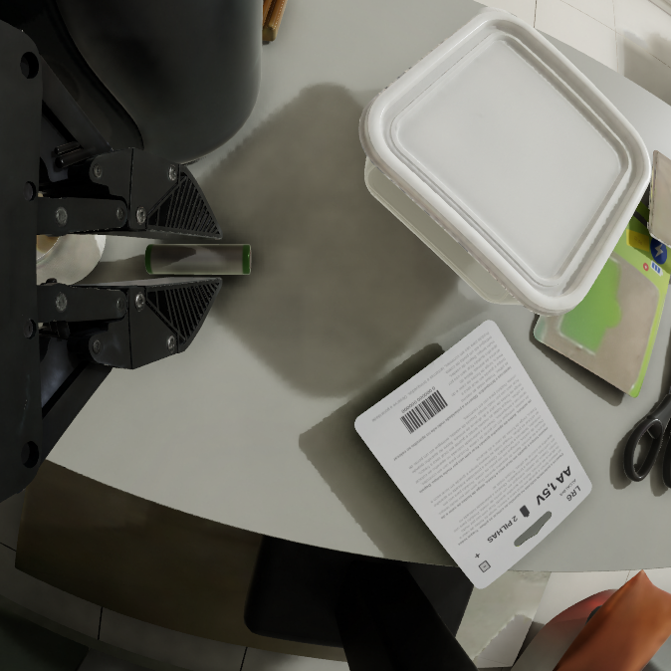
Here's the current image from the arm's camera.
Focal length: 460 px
1. Check which is nearer my gripper tips — the battery @ x=233, y=262 or the battery packet @ x=490, y=434.
the battery
2. Up-down offset from the TCP line to the surface at x=577, y=243, per the wrist camera?
up: 7 mm
3. Along the approach vector, what's the offset from the TCP to the surface at x=280, y=335?
roughly 20 mm
4. How far must the end effector travel sideways and vertically to aim directly at the surface at x=280, y=335?
right: 34 mm / down: 36 mm
5. How far forward must the end effector still travel before its fingertips draw even with the surface at x=577, y=243?
roughly 13 mm
6. How should I move, left or right, to get my gripper in line with the surface at x=577, y=243?
right
